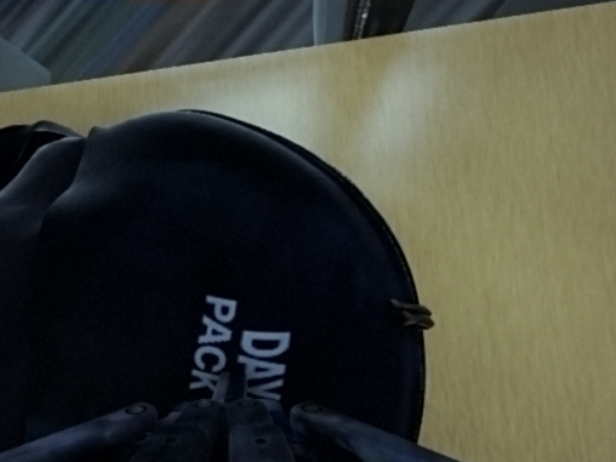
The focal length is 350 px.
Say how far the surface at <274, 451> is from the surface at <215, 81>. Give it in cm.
32.4 cm
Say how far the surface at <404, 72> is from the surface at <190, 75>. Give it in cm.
19.2 cm
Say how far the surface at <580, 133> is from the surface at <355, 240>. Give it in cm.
25.6 cm
